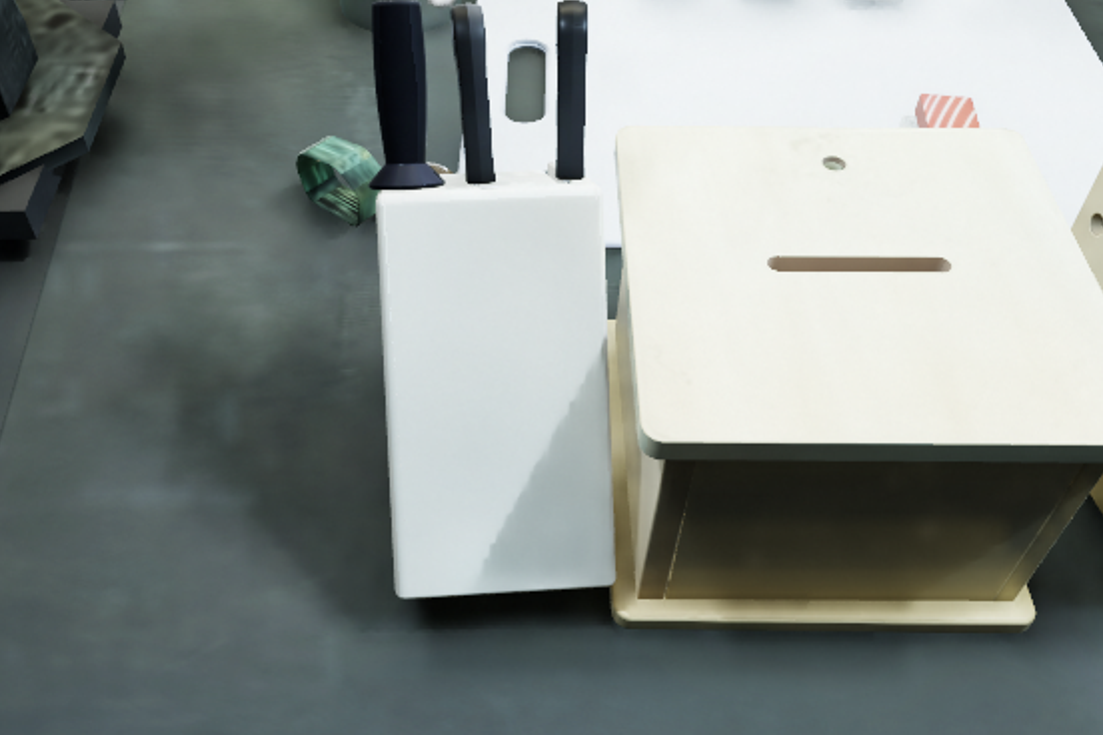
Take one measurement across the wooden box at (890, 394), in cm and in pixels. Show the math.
Physical size: about 18.2 cm
Endpoints: (890, 127), (890, 633)
Apparent size = 633 - 127 = 506 px
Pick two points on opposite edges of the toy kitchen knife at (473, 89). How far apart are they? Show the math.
Physical size: about 5.4 cm
Endpoints: (465, 4), (483, 183)
Apparent size = sqrt((483 - 465)^2 + (183 - 4)^2) = 180 px
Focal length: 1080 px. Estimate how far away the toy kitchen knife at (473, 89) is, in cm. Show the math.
Distance = focal length * physical size / apparent size = 1080 * 5.4 / 180 = 32.4 cm
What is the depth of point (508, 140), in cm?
56.3
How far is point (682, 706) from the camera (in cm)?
36.6
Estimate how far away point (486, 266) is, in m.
0.335
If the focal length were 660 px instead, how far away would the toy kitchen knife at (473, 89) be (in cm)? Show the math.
Distance = focal length * physical size / apparent size = 660 * 5.4 / 180 = 19.8 cm
